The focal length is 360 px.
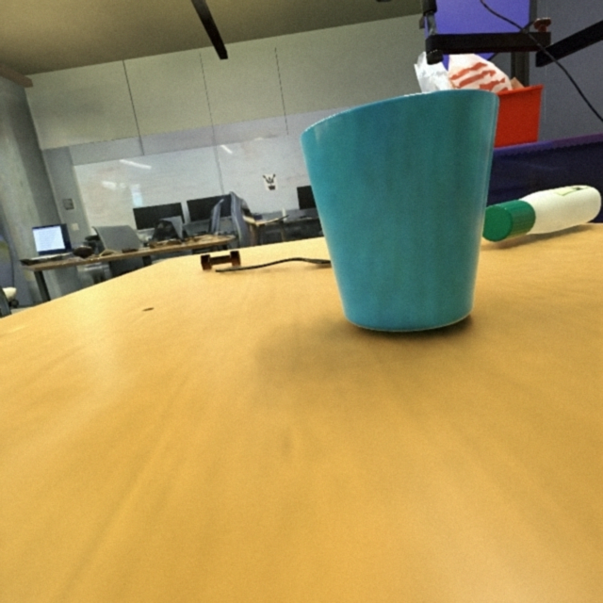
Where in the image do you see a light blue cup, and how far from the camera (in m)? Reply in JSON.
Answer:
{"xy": [399, 150], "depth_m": 0.118}

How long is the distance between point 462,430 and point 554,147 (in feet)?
5.05

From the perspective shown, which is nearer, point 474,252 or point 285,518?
point 285,518

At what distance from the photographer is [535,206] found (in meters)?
0.33

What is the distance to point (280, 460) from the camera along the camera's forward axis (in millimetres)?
82

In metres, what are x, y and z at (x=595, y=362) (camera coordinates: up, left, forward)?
(-0.018, -0.086, 0.105)

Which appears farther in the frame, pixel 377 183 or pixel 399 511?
pixel 377 183

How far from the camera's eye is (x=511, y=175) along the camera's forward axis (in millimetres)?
1281

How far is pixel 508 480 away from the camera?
0.07m

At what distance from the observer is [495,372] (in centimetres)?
10.8

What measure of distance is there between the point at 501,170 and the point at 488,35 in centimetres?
76.9

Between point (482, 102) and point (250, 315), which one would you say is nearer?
point (482, 102)

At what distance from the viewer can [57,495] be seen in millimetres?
81

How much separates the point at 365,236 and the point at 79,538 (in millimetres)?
116

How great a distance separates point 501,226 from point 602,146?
1.37m

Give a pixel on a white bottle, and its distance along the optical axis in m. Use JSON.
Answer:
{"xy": [553, 216], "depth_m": 0.336}

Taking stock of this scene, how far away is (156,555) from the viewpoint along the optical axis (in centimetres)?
6.2

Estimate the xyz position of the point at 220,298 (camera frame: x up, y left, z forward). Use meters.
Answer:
(0.003, 0.062, 0.276)

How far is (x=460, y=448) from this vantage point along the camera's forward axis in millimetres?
78
